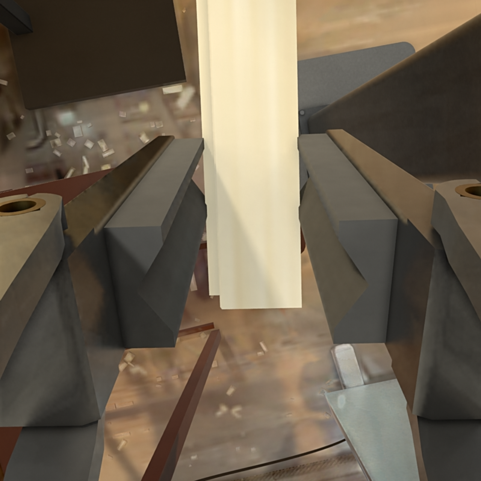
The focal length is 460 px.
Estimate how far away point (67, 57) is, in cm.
105.9
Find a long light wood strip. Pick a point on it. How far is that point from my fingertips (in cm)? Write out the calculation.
Where the fingertips would meet: pixel (251, 174), depth ≈ 11.8 cm
Long light wood strip: pixel (253, 55), depth ≈ 11.0 cm
Forward = object depth - fingertip depth = 11.0 - 11.8 = -0.8 cm
Right of the fingertips ≈ 0.0 cm
Down from the fingertips ≈ -2.7 cm
Straight-line distance = √(forward² + right² + down²) = √((-0.8)² + 0.0² + (-2.7)²) = 2.8 cm
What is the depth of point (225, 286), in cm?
11.8
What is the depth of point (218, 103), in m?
0.11
